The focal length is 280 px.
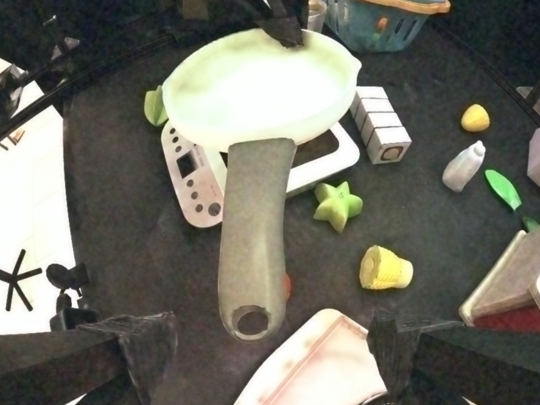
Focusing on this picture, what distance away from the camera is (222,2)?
0.397 m

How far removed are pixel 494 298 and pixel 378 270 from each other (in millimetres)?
117

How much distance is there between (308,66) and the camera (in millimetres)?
186

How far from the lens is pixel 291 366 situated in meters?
0.198

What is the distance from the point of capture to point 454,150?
310 millimetres

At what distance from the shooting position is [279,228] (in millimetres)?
92

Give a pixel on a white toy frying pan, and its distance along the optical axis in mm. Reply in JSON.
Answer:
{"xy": [276, 88], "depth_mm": 186}

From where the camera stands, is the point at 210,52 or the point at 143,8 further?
the point at 143,8

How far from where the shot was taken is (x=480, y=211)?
26.9 cm

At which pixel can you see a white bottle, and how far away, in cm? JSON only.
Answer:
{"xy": [464, 171], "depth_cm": 25.0}

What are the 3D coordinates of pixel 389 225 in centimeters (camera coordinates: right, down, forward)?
(12.1, 2.2, 26.6)

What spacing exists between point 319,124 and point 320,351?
183mm

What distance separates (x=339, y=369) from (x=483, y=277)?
0.600 ft

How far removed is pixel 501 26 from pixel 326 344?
610 millimetres

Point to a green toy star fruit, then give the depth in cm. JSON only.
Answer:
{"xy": [331, 197], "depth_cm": 25.0}

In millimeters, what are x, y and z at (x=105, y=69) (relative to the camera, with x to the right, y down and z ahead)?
(-295, -238, 407)

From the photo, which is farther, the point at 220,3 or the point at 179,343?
the point at 220,3

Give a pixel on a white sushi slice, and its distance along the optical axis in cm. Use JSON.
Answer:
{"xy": [398, 143], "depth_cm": 26.9}

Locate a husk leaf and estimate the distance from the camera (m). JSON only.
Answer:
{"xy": [497, 179], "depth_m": 0.285}

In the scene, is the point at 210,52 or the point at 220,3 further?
the point at 220,3

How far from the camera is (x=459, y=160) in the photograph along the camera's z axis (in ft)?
0.834

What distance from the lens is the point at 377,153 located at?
282 millimetres
